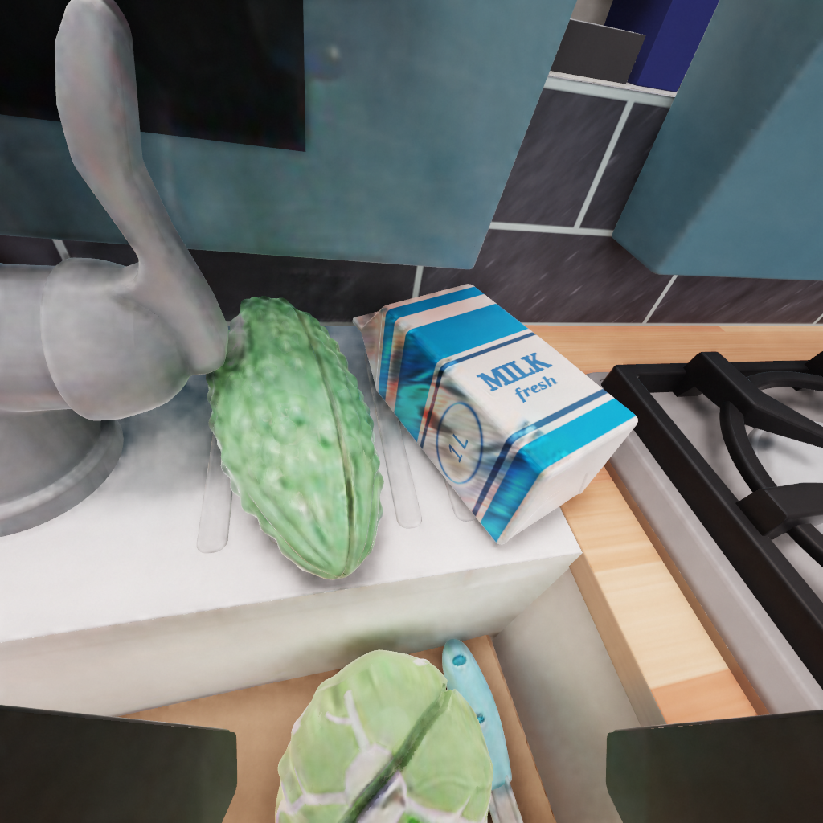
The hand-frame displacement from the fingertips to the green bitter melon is 3 centimetres to the left, 5 centimetres up and 1 centimetre forward.
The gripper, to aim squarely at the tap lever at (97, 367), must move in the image up.
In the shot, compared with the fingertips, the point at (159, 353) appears higher.
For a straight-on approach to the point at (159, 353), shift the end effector 6 centimetres to the left and 8 centimetres up.
